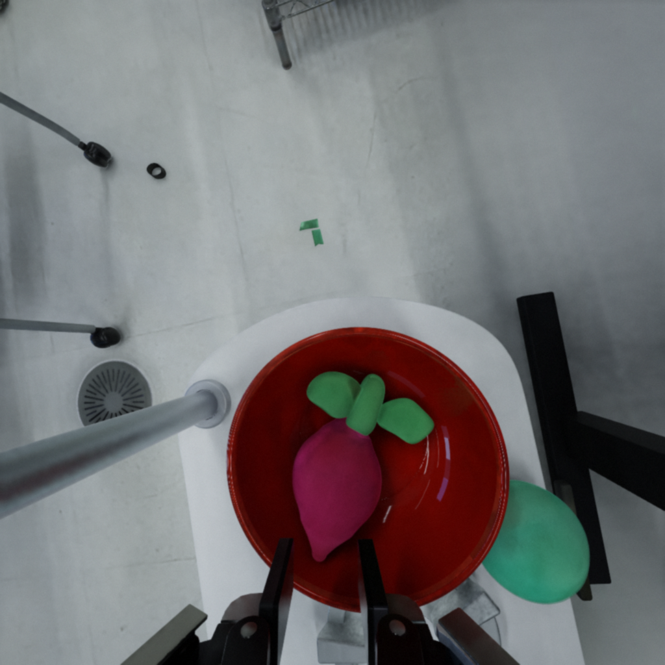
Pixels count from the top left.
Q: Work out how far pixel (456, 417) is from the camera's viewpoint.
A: The depth is 6.8 in.
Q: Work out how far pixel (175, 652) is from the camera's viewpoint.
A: The depth is 2.9 in.
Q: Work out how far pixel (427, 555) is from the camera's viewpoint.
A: The depth is 6.4 in.
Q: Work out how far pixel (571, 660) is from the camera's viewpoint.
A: The depth is 8.1 in.
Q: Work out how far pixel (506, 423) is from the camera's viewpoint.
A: The depth is 8.5 in.
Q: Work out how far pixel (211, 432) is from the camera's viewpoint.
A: The depth is 9.7 in.
